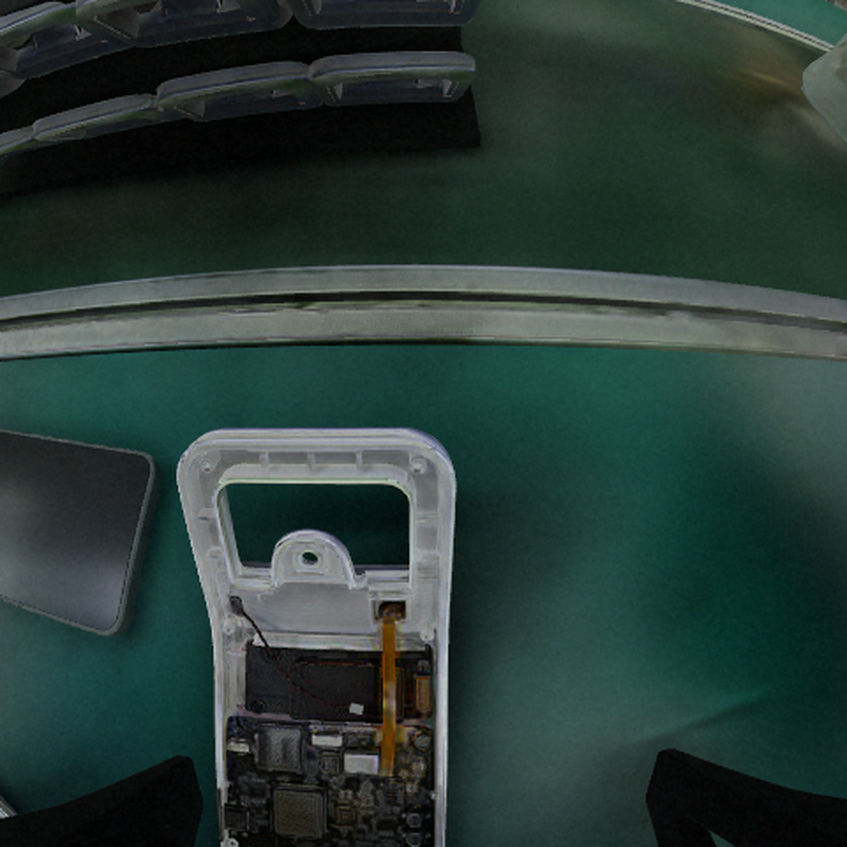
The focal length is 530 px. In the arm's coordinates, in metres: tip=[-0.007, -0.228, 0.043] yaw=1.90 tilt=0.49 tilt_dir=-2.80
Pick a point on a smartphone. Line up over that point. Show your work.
Smartphone: at (53, 551)
Going straight down, the gripper lands at: (420, 735)
Offset right in the picture: about -0.141 m
Offset up in the picture: about 0.054 m
Picture right, in the arm's axes = (cos(yaw), sin(yaw)) = (cos(1.90), sin(1.90)) = (-0.323, 0.946)
Picture up, in the arm's axes = (-sin(yaw), cos(yaw)) = (-0.946, -0.323)
Move = offset right * picture right + offset up * picture up = -0.141 * (-0.323, 0.946) + 0.054 * (-0.946, -0.323) = (-0.006, -0.151) m
Target = tip + move = (-0.007, -0.228) + (-0.006, -0.151) = (-0.013, -0.379) m
Distance to move = sqrt((-0.006)^2 + (-0.151)^2) = 0.151 m
Already lined up (within 0.02 m)? 0.151 >= 0.02, so no
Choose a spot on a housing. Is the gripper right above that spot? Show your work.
Housing: at (420, 74)
Going straight down, the gripper lands at: (420, 735)
Offset right in the picture: about 0.004 m
Offset up in the picture: about 0.252 m
Picture right, in the arm's axes = (cos(yaw), sin(yaw)) = (cos(1.90), sin(1.90)) = (-0.323, 0.946)
Picture up, in the arm's axes = (-sin(yaw), cos(yaw)) = (-0.946, -0.323)
Move = offset right * picture right + offset up * picture up = 0.004 * (-0.323, 0.946) + 0.252 * (-0.946, -0.323) = (-0.240, -0.078) m
Target = tip + move = (-0.007, -0.228) + (-0.240, -0.078) = (-0.247, -0.306) m
Distance to move = sqrt((-0.240)^2 + (-0.078)^2) = 0.252 m
Lined up (within 0.02 m)? 0.252 >= 0.02, so no
